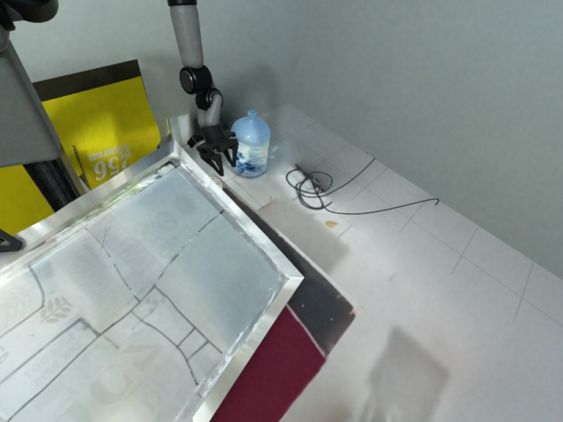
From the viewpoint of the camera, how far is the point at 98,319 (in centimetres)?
47.3

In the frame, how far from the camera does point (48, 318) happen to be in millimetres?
438

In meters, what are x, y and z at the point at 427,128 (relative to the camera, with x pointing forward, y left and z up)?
(2.132, -1.055, 0.601)

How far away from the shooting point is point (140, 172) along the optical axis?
604 mm

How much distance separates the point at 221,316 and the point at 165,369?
0.454ft

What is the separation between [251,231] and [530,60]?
190.0cm

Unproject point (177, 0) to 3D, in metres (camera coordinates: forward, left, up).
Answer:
(0.585, 0.222, 0.445)

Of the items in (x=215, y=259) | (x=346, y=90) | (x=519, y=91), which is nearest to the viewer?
(x=215, y=259)

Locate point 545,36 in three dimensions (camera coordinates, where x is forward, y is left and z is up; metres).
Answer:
(1.535, -1.354, 0.896)

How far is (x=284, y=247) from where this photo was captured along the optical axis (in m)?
0.83

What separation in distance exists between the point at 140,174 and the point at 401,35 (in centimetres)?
205.8

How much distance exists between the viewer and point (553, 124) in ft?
5.52

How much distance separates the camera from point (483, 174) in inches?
80.29

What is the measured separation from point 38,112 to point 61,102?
78.8cm

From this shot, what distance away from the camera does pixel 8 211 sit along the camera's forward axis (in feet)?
4.15

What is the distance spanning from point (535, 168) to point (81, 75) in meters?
2.57

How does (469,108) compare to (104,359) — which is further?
(469,108)

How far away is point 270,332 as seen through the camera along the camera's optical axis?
2.190ft

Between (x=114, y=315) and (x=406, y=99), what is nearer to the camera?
(x=114, y=315)

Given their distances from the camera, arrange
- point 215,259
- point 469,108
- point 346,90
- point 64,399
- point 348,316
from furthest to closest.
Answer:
point 346,90 → point 469,108 → point 348,316 → point 215,259 → point 64,399

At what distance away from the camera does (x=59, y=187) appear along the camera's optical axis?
0.90m

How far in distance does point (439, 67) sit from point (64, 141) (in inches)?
88.05

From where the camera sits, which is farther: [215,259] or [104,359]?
[215,259]
